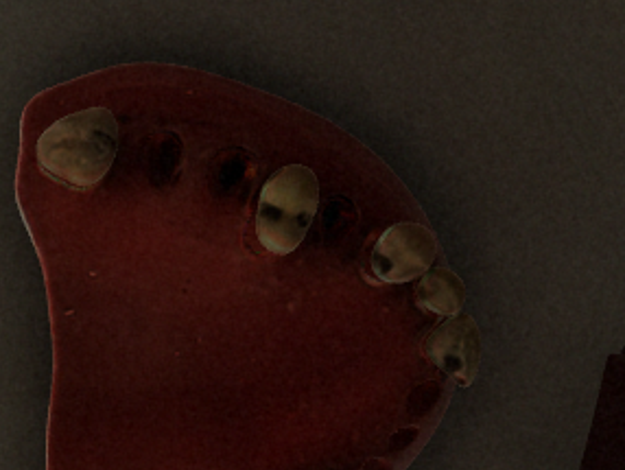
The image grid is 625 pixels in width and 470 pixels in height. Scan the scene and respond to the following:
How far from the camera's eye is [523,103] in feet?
0.348

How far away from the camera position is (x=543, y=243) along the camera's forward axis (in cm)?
11.1

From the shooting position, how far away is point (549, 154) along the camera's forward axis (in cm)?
10.8

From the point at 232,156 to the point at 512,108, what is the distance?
0.052 metres

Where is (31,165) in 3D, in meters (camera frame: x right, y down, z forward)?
(-0.038, -0.010, 0.080)

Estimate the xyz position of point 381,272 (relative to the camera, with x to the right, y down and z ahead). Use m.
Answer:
(0.008, 0.004, 0.077)

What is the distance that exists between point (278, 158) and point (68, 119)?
0.089 feet

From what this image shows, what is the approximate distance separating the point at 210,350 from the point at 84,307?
2.1 centimetres

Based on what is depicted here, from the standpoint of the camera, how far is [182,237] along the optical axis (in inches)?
3.30

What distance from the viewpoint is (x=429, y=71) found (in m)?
0.104

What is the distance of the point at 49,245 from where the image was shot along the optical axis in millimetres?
85

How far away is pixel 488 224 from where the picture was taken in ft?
0.359

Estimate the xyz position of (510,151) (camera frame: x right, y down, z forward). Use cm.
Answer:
(3.5, -1.5, 10.7)

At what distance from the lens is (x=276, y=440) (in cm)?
9.1

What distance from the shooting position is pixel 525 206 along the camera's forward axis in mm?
109
